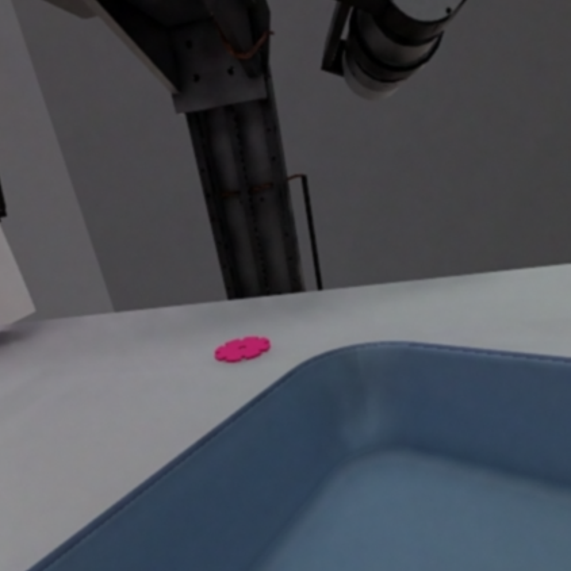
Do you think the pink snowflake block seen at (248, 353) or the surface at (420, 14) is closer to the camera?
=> The pink snowflake block seen at (248, 353).
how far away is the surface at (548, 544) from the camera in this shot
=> Approx. 91 mm.
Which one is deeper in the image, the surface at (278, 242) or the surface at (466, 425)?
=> The surface at (278, 242).
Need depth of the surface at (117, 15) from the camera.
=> Approx. 526 mm.
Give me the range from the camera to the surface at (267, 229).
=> Approx. 771 mm.
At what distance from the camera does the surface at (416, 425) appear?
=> Approx. 130 mm.
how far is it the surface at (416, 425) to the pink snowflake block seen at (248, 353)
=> Approx. 126 mm.
